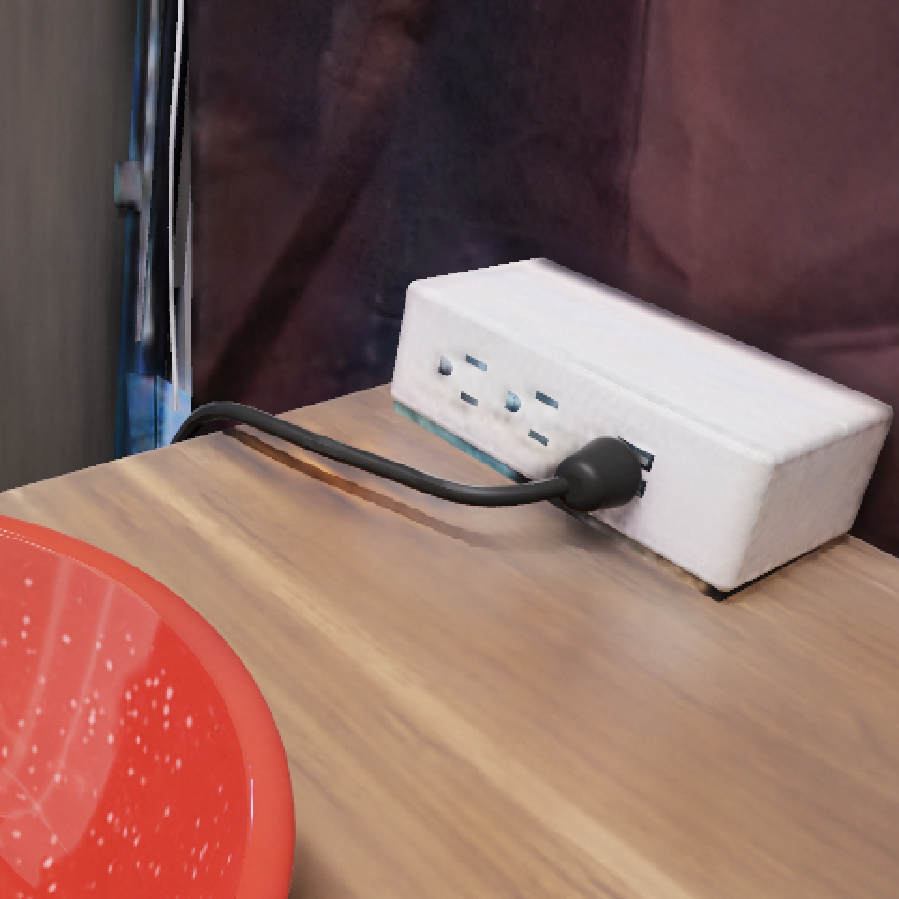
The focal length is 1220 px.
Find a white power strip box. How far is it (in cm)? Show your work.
Location: (684, 401)
Edge pixels: (401, 332), (852, 524)
Apparent span = √((852 − 401)² + (524 − 332)²) = 490 px
Actual span ≈ 15.3 cm
Depth = focal length × actual span ÷ apparent span = 1220 × 15.3 ÷ 490 = 38.1 cm
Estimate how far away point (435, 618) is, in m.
0.33
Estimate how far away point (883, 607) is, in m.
0.35
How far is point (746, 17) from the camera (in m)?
0.37
